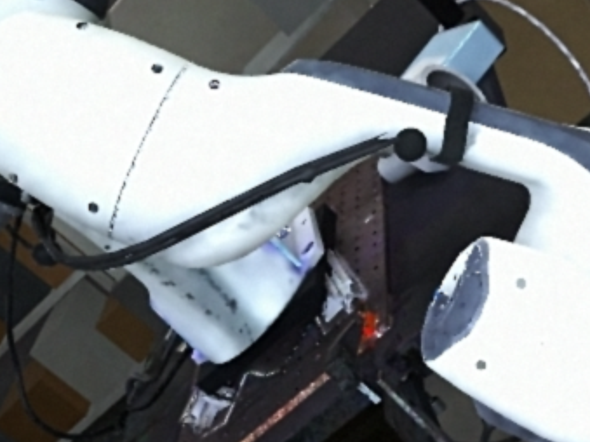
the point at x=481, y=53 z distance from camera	123.9 cm
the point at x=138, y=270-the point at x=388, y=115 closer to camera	the point at x=388, y=115
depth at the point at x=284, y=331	106.5 cm
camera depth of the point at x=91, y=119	58.3 cm
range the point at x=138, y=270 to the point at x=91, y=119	48.5 cm
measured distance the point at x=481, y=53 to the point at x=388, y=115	66.3 cm
